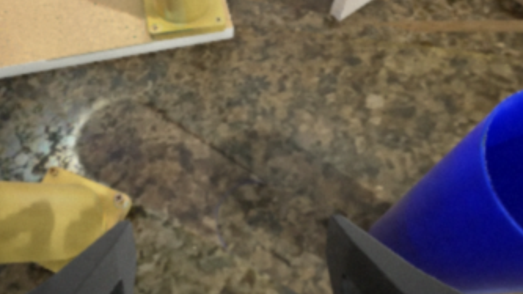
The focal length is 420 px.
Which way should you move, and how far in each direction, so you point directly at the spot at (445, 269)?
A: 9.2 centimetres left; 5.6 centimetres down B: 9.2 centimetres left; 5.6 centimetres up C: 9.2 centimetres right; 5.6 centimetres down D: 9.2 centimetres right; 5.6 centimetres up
C
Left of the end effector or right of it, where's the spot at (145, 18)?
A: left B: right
A
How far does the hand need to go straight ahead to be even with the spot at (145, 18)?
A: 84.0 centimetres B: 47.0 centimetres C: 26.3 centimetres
C
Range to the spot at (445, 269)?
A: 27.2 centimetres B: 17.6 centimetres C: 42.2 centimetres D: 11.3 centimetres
B
